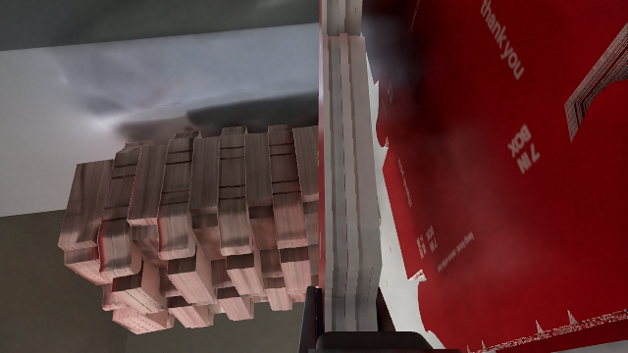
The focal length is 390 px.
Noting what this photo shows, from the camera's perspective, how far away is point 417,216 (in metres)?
0.29

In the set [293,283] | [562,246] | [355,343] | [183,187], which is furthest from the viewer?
[293,283]

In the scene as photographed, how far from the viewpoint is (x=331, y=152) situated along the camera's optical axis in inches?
5.44

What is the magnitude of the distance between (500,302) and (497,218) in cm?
4.1

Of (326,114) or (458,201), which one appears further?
(458,201)

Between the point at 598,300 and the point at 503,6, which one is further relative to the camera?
the point at 503,6

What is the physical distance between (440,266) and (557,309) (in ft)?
0.37

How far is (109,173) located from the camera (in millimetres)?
626

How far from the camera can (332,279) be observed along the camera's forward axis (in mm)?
121

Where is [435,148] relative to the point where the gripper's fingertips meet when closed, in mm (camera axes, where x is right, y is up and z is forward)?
(64, 75, 75)

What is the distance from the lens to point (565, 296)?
14.0 centimetres

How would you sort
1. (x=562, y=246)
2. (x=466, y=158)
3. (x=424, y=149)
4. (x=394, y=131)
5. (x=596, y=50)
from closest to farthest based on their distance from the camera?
(x=596, y=50)
(x=562, y=246)
(x=466, y=158)
(x=424, y=149)
(x=394, y=131)

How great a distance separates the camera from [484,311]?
0.20 metres

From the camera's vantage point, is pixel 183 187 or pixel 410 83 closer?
pixel 410 83

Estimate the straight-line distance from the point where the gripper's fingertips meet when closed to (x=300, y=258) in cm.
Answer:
43.9

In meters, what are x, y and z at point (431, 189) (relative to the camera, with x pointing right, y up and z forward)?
(0.078, -0.009, 0.258)

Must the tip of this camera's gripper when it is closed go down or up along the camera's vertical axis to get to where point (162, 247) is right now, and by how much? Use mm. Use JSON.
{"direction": "down", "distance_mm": 45}

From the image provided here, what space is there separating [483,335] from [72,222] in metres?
0.59

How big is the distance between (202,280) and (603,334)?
0.54 meters

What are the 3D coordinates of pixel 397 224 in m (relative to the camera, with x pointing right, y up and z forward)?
(0.075, -0.043, 0.348)

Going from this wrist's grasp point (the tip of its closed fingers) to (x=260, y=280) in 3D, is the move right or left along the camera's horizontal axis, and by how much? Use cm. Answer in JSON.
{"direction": "left", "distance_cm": 10.3}

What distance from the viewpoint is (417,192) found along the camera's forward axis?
0.29m

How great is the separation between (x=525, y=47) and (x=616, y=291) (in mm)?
89

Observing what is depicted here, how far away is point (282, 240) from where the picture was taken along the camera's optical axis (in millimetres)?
573

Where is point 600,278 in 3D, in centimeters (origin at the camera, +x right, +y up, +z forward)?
(9.1, -3.3, 12.3)

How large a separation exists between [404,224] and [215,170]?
0.38m

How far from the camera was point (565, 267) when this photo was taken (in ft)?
0.45
